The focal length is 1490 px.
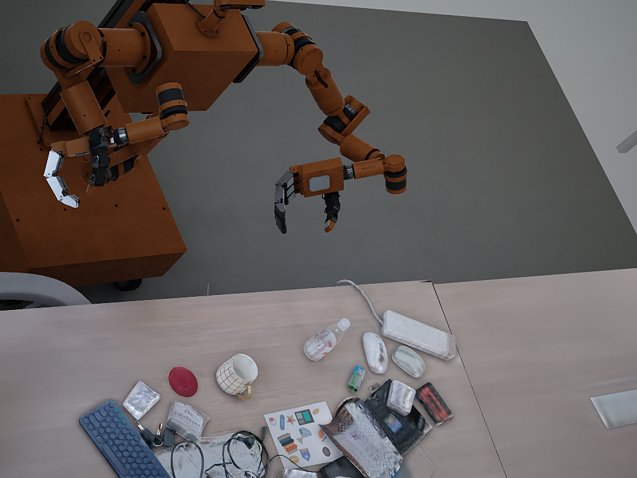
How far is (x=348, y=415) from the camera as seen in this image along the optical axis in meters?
4.145

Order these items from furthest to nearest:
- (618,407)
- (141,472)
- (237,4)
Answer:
(618,407) > (237,4) > (141,472)

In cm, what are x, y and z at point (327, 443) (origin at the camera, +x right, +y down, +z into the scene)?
(2.5, 55.6, 405.9)

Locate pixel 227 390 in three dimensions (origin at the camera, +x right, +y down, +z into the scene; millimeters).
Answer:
(-241, 400, 3944)

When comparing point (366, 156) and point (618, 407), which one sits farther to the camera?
point (618, 407)

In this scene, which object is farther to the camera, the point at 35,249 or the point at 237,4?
the point at 35,249

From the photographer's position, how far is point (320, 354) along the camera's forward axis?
4162 mm

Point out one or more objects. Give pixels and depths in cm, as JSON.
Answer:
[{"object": "black notebook", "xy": [407, 427], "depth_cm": 424.7}, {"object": "white grid mug", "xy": [244, 370], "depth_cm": 399.9}, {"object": "clear white packet", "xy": [195, 422], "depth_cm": 382.1}, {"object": "crinkled rectangular sheet", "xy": [348, 421], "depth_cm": 413.5}, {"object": "small clear bottle", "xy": [333, 332], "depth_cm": 410.5}, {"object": "long white block", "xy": [401, 329], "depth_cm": 441.8}]

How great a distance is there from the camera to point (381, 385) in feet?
14.076

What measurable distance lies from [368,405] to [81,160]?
4.076ft

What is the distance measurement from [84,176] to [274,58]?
0.712 metres

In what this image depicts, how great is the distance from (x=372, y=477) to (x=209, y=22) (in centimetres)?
131.6

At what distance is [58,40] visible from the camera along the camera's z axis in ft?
12.745

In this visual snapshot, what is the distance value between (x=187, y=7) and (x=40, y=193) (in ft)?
2.647

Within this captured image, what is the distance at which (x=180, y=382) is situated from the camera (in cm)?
388.3

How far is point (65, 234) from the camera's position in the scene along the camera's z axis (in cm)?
450.8

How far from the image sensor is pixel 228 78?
427.6 cm

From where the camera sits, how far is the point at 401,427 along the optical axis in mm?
4236
